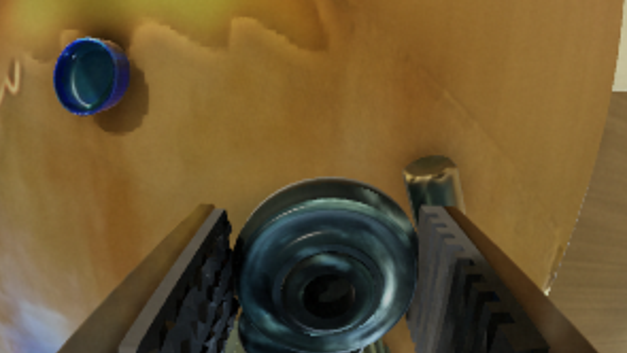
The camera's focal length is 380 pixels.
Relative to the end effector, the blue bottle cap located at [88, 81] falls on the left.
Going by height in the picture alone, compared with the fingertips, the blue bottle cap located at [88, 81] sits higher.
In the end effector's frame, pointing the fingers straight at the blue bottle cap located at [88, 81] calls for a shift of 123 mm to the left and 40 mm up.
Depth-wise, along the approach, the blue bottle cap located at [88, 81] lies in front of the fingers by 117 mm.
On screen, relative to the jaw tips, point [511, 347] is lower.
